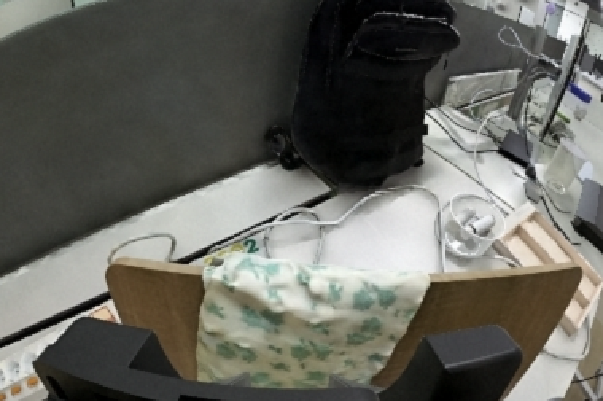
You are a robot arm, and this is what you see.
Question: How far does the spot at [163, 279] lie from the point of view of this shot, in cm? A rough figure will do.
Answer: 17cm.

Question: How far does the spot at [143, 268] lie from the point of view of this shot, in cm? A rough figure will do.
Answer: 16cm.

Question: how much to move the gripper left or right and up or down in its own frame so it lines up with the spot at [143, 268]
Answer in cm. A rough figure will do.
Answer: 9cm to the left; 4cm up.

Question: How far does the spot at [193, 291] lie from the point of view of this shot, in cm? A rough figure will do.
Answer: 17cm.

